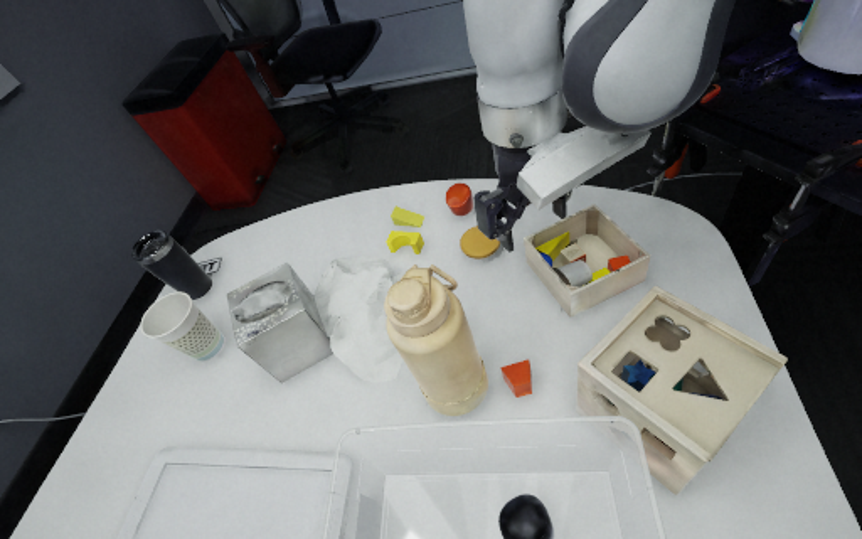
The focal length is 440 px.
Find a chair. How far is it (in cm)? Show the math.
Location: (340, 46)
Endpoints: (271, 94), (381, 27)
Apparent size = √((381 − 271)² + (94 − 27)²) = 129 px
Real size ≈ 60.6 cm
Depth = focal length × real size ÷ apparent size = 440 × 60.6 ÷ 129 = 206.7 cm
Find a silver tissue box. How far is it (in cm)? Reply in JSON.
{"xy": [282, 320], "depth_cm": 62.4}
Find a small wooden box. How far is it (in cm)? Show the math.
Location: (605, 238)
Endpoints: (541, 281), (629, 237)
Apparent size = √((629 − 541)² + (281 − 237)²) = 98 px
Real size ≈ 14.5 cm
Depth = focal length × real size ÷ apparent size = 440 × 14.5 ÷ 98 = 65.1 cm
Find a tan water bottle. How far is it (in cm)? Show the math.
Location: (448, 361)
Endpoints: (412, 373), (474, 341)
Apparent size = √((474 − 412)² + (373 − 341)²) = 70 px
Real size ≈ 8.4 cm
Depth = focal length × real size ÷ apparent size = 440 × 8.4 ÷ 70 = 52.8 cm
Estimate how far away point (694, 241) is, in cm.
69.4
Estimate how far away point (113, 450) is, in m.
0.710
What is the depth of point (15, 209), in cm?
147.8
